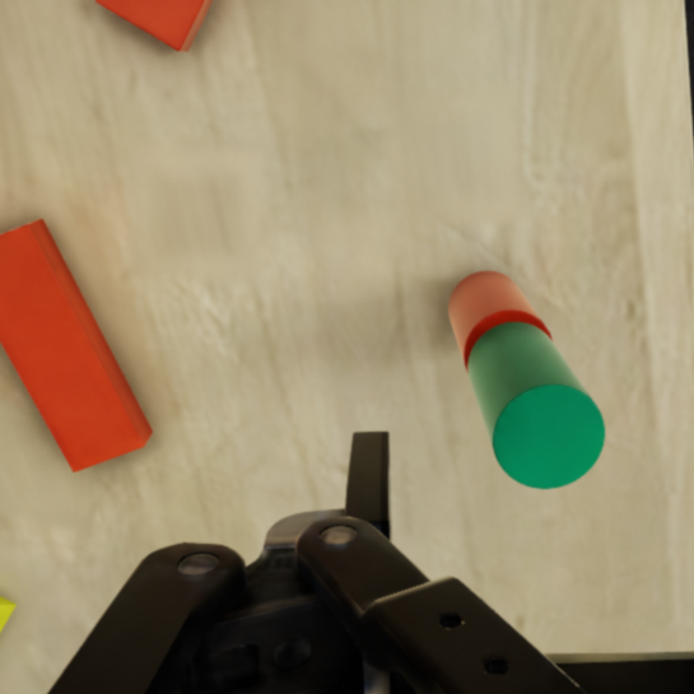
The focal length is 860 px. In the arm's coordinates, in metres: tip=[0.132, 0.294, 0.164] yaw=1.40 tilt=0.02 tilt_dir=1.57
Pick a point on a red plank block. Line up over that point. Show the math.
Red plank block: pixel (55, 307)
Going straight down, the gripper lands at: (484, 319)
Offset right in the picture ~ -0.149 m
Offset up in the picture ~ -0.003 m
Picture right, in the arm's axes = (cos(yaw), sin(yaw)) = (cos(1.40), sin(1.40)) = (0.170, 0.985)
Picture up, in the arm's axes = (-sin(yaw), cos(yaw)) = (-0.985, 0.170)
Move = offset right * picture right + offset up * picture up = -0.149 * (0.170, 0.985) + (-0.003) * (-0.985, 0.170) = (-0.022, -0.147) m
Target = tip + move = (0.132, 0.294) + (-0.022, -0.147) = (0.110, 0.147) m
Distance to move = sqrt((-0.022)**2 + (-0.147)**2) = 0.149 m
Lined up before moving (within 0.02 m)? 0.149 >= 0.02, so no
